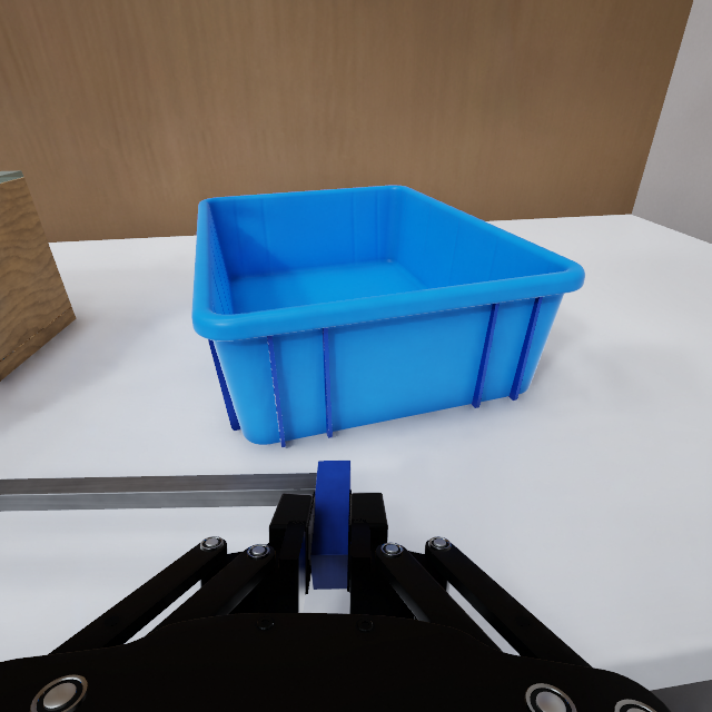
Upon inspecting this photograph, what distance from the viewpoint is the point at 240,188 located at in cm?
50.7

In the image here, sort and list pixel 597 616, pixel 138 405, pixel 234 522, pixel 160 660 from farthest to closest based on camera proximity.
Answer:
pixel 138 405, pixel 234 522, pixel 597 616, pixel 160 660

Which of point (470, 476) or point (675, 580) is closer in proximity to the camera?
point (675, 580)

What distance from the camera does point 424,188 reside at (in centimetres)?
53.3

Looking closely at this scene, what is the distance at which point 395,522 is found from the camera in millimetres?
169

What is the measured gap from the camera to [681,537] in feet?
0.529

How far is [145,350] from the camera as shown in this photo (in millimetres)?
287

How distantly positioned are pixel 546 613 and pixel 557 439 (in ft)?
0.286

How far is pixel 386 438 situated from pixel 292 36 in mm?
433

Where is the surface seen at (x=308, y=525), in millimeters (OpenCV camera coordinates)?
(-11, 39, 102)

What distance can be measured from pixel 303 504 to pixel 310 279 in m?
0.291

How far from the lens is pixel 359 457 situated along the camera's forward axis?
19.9 centimetres

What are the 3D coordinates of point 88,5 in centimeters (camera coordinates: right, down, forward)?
(-24.7, -32.4, 41.1)

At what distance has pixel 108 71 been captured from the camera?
0.438 metres

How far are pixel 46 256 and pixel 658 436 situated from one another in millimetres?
374

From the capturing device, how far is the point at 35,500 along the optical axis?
0.435 ft

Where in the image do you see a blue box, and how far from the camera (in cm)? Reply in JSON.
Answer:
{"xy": [484, 310], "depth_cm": 19.8}

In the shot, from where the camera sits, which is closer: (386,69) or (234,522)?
(234,522)
